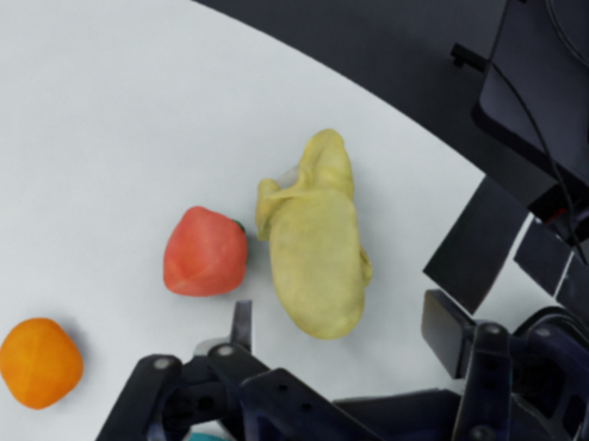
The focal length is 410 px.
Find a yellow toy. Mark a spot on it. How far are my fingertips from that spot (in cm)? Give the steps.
Where the fingertips would meet: pixel (337, 308), depth ≈ 16.9 cm
Yellow toy: pixel (333, 297), depth ≈ 19.1 cm
Ahead = object depth − fingertip depth = 19.1 − 16.9 = 2.2 cm
Right of the fingertips ≈ 0.3 cm
Down from the fingertips ≈ -0.3 cm
Straight-line distance = √(ahead² + right² + down²) = √(2.2² + 0.3² + (-0.3)²) = 2.2 cm
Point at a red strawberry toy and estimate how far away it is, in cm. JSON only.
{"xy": [190, 258], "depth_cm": 21.9}
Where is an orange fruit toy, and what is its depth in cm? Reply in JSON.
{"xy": [41, 351], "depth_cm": 21.6}
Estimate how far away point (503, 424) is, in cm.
6.8
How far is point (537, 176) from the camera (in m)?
1.135
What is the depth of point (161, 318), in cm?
26.0
